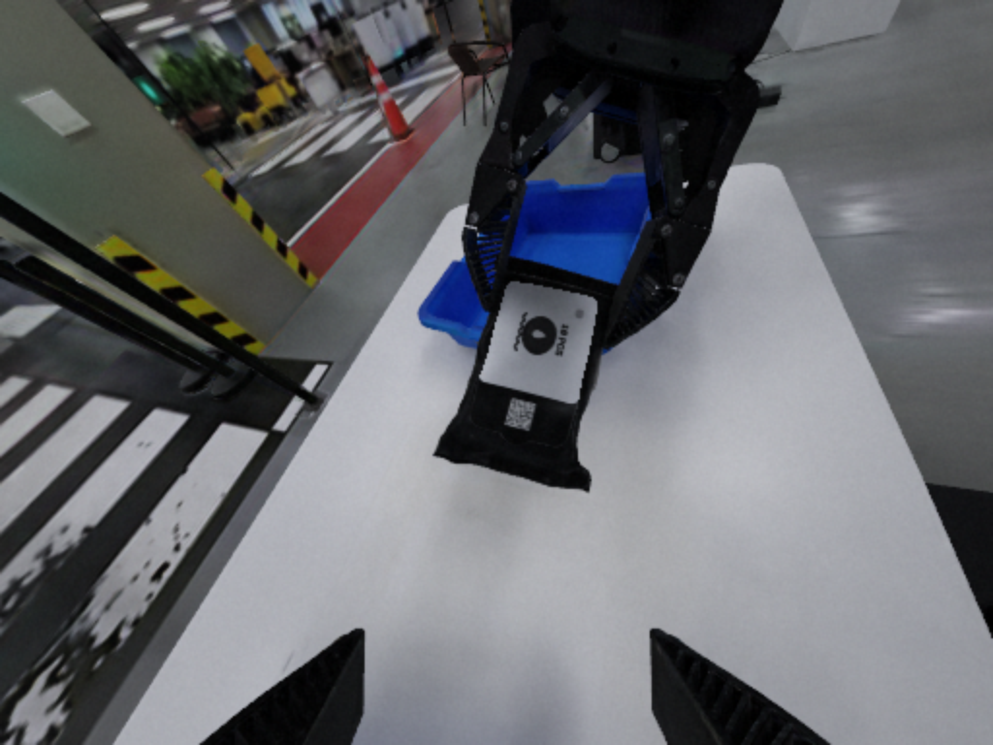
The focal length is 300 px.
Q: If I wanted my jaws lined up with the black packet @ column 544, row 313, how far would I slide sideways, in centimeters? Positive means right.
A: 2.3
Q: fingertips to the black packet @ column 544, row 313, forward component along the gripper's pointing direction only, in centimeters?
A: 5.0
Q: Fingertips: closer than 35cm to the surface at column 776, row 656?
A: Yes
Q: sideways and vertical correction to aim the gripper at the surface at column 864, row 674, in centimeters? Positive means right and down.
A: [21.7, 8.4]
Q: Project the fingertip-to-surface at column 491, row 148 vector onto the approach axis: how long is it, in centimeters?
A: 2.2
Q: distance left right from fingers to the surface at column 491, row 148, in centimeters? Use signs: + is right.
A: -0.6
